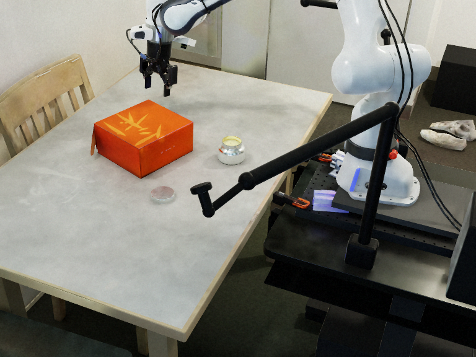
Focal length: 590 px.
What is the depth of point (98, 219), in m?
1.504
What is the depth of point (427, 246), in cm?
147.2
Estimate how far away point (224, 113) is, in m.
1.989
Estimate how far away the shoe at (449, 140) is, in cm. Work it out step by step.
Actual size ≈ 25.3 cm
Endpoints: (420, 134), (466, 145)
Apparent size = √((466 − 420)² + (145 − 134)²) = 47 px
Distance from the camera = focal length × actual size / apparent size = 590 × 25.3 / 47 = 317.6 cm
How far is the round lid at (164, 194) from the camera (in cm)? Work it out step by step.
Actual size ≈ 6.3 cm
Endpoints: (151, 194), (174, 194)
Apparent size = 174 − 151 = 23 px
Distance from the camera = focal length × actual size / apparent size = 590 × 6.3 / 23 = 161.6 cm
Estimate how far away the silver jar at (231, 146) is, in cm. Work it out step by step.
Actual size ≈ 9.3 cm
Endpoints: (231, 135), (231, 165)
Apparent size = 165 − 135 = 30 px
Distance from the camera = focal length × actual size / apparent size = 590 × 9.3 / 30 = 182.9 cm
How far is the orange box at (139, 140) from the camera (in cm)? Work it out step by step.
Actual size ≈ 27.4 cm
Endpoints: (104, 156), (189, 119)
Apparent size = √((189 − 104)² + (156 − 119)²) = 93 px
Distance from the camera = focal length × actual size / apparent size = 590 × 27.4 / 93 = 173.8 cm
